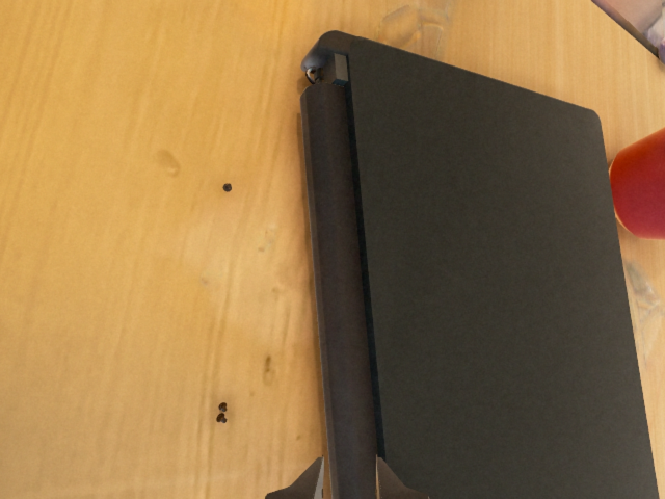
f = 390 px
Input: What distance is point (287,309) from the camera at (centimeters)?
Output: The camera is 18.2 centimeters from point (287,309).
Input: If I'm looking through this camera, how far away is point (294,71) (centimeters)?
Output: Its depth is about 20.0 centimeters.
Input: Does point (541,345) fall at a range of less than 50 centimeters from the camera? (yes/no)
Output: Yes
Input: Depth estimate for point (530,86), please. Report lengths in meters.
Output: Roughly 0.293 meters.
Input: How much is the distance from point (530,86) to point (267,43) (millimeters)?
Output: I'd say 209 millimeters.
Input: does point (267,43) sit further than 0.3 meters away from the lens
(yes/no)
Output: No
